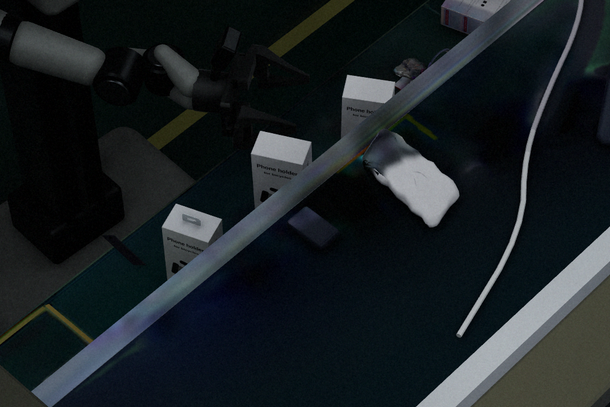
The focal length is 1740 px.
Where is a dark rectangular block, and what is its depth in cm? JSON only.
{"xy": [300, 222], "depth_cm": 195.0}
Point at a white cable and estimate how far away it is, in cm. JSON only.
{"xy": [474, 307], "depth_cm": 188.6}
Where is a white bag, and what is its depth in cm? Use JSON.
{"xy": [410, 182], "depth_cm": 198.0}
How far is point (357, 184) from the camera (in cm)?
199.9
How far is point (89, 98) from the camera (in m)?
2.766
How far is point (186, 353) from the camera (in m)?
1.859
